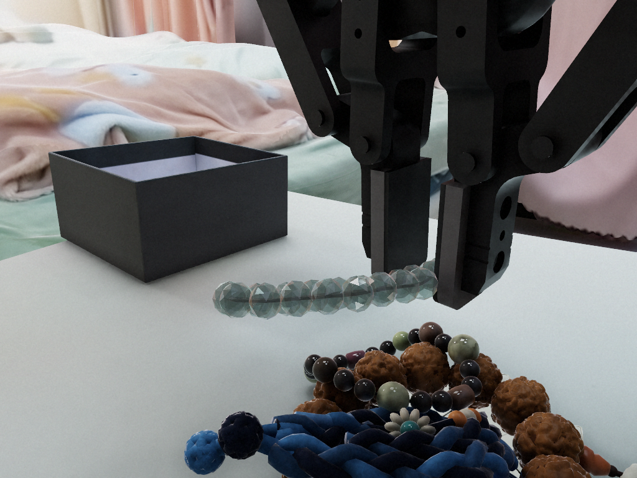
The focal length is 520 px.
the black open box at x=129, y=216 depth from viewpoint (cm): 28.4
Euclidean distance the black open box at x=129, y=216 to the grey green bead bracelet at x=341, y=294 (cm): 19.3
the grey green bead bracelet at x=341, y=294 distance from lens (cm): 12.7
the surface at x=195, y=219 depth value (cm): 30.7
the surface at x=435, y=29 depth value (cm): 12.6
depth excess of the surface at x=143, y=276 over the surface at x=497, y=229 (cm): 15.3
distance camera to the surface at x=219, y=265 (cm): 32.1
